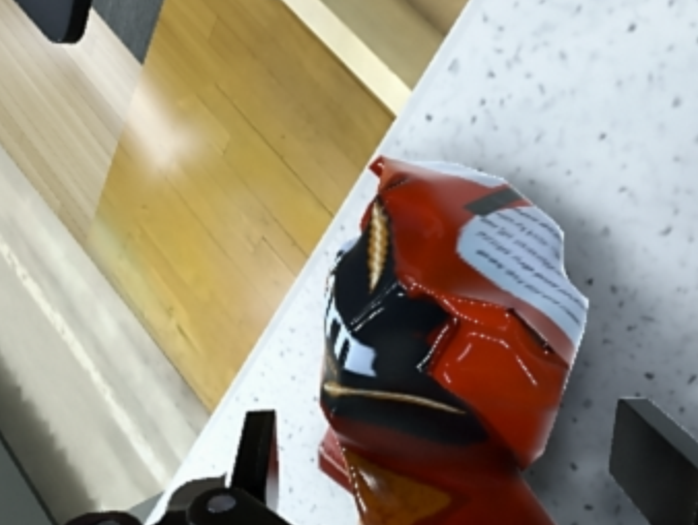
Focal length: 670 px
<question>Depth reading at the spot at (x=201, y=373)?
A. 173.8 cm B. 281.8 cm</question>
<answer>A. 173.8 cm</answer>
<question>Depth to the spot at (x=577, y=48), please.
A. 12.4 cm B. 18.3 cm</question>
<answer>B. 18.3 cm</answer>
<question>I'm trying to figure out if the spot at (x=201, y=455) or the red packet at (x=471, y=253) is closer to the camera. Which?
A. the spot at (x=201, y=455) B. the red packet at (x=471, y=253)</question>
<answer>B. the red packet at (x=471, y=253)</answer>
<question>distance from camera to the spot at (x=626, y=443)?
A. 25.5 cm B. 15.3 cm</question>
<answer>B. 15.3 cm</answer>
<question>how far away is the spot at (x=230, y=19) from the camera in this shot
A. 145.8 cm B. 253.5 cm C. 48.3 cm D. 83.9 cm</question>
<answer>A. 145.8 cm</answer>
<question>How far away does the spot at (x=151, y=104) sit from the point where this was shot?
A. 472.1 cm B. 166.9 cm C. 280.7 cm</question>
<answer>B. 166.9 cm</answer>
